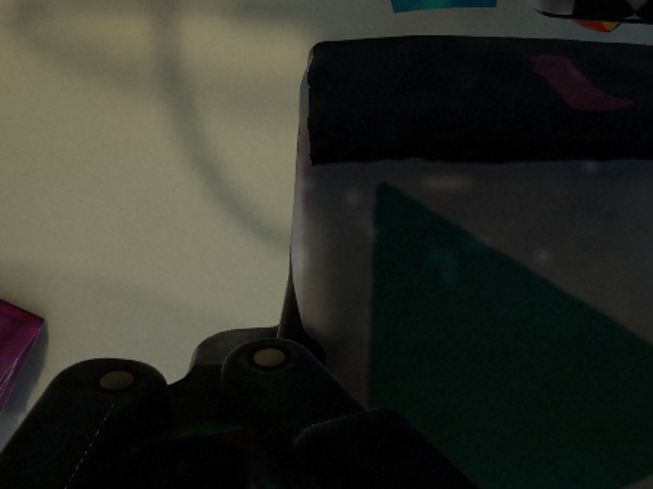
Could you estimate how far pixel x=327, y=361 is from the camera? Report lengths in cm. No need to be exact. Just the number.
13
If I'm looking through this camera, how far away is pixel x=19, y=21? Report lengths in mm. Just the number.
357
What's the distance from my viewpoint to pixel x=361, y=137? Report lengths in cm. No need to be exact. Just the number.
13
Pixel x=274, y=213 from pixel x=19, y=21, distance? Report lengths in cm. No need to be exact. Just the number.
12
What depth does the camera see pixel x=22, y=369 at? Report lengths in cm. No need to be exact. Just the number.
41
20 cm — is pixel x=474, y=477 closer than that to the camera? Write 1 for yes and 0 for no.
1
